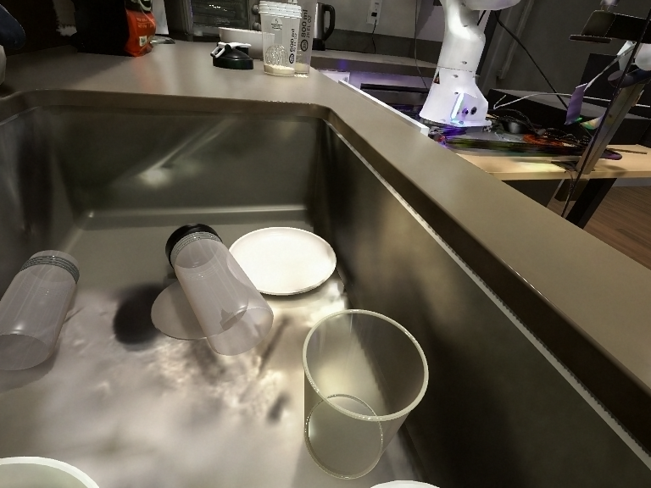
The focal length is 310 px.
<question>Taking point [574, 446] as the reference, how far behind it is point [22, 221] in depth?
[A] 22 centimeters
[B] 35 centimeters
[C] 14 centimeters</question>
<answer>[A]</answer>
<question>Say the depth of the open shaker without lid at [277, 55].
[A] 70 centimeters
[B] 39 centimeters</question>
<answer>[A]</answer>
<question>Is it the case that the clear jar at [223, 297] lies farther from the camera than point [528, 385]?
[A] No
[B] Yes</question>
<answer>[B]</answer>
<question>Going by depth from the camera, is the white saucer at [267, 250] the nearer one relative to the tall glass at [379, 374]?
[A] No
[B] Yes</question>
<answer>[A]</answer>
<question>Compute the depth of point [389, 50] in camera coordinates.
[A] 812 centimeters
[B] 95 centimeters
[C] 194 centimeters
[D] 397 centimeters</question>
<answer>[C]</answer>
